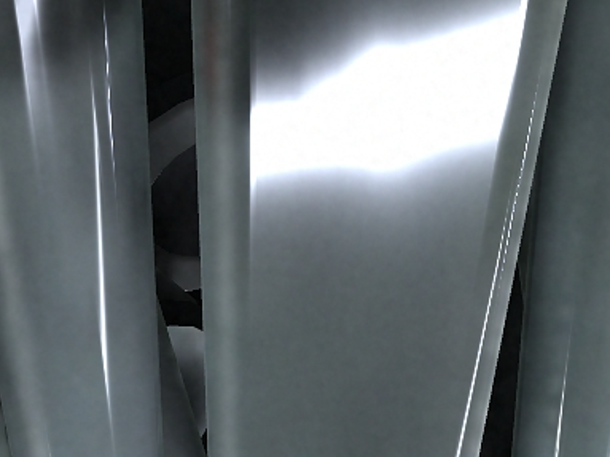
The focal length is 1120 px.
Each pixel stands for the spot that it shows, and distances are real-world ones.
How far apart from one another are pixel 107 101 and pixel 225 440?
0.036 m

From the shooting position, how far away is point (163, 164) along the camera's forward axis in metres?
0.189

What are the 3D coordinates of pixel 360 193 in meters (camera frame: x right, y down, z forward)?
(0.004, -0.003, 0.088)

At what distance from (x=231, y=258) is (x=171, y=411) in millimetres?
74

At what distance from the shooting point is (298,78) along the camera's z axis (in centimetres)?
8.0

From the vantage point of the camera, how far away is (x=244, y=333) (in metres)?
0.097

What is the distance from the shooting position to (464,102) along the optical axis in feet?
0.272

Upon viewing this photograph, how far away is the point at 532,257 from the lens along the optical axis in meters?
0.145

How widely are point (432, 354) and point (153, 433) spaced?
3.8 cm

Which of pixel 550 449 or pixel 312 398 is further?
pixel 550 449

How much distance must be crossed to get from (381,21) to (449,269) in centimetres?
2.4

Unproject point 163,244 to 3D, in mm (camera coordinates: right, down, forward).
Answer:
(-26, 3, 203)

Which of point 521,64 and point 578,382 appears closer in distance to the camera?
point 521,64

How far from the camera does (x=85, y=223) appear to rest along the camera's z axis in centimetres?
9.5

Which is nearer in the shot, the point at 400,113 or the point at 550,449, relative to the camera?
the point at 400,113

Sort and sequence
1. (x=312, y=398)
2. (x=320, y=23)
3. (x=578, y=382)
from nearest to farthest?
(x=320, y=23), (x=312, y=398), (x=578, y=382)

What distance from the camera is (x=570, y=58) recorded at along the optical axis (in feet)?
0.394

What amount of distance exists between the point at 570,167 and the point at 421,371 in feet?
0.128

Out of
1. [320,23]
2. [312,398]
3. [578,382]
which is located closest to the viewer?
[320,23]

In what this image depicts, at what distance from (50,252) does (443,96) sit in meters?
0.037

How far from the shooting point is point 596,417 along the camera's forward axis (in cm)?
15.2

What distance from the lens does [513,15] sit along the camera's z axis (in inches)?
3.09

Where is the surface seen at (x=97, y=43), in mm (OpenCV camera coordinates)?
(-16, -14, 85)
